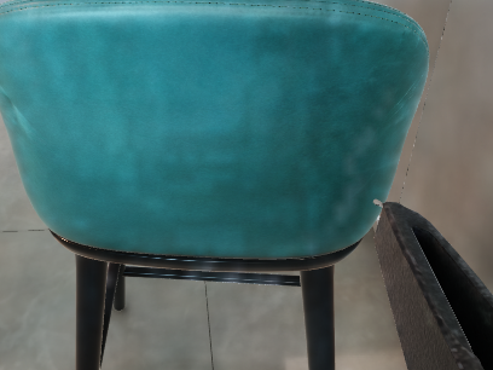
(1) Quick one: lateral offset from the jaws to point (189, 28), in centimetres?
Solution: 1.9 cm to the right
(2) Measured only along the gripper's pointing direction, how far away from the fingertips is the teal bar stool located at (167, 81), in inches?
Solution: 12.2 in
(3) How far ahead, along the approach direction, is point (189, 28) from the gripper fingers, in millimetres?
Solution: 303 mm
